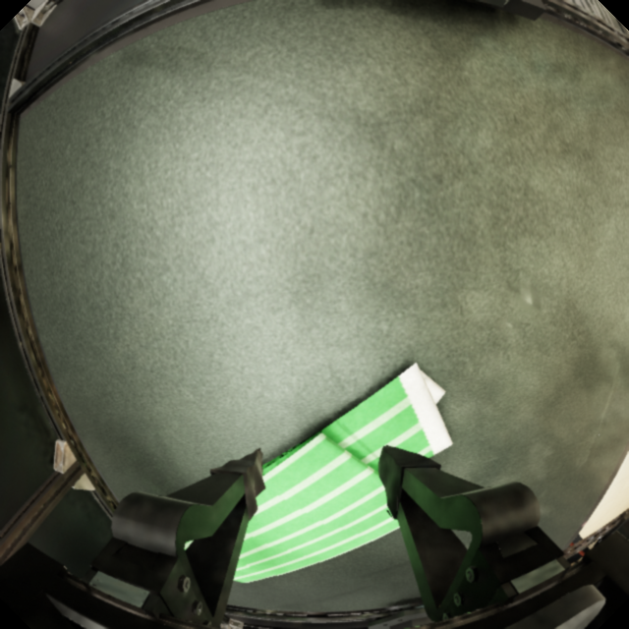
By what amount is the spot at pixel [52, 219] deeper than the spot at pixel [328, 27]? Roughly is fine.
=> approx. 4 cm
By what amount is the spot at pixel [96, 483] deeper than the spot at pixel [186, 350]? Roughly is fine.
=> approx. 5 cm
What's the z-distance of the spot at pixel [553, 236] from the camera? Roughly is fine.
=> approx. 16 cm
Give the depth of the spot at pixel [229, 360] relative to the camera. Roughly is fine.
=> approx. 20 cm
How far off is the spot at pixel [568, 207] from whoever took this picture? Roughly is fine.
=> approx. 16 cm
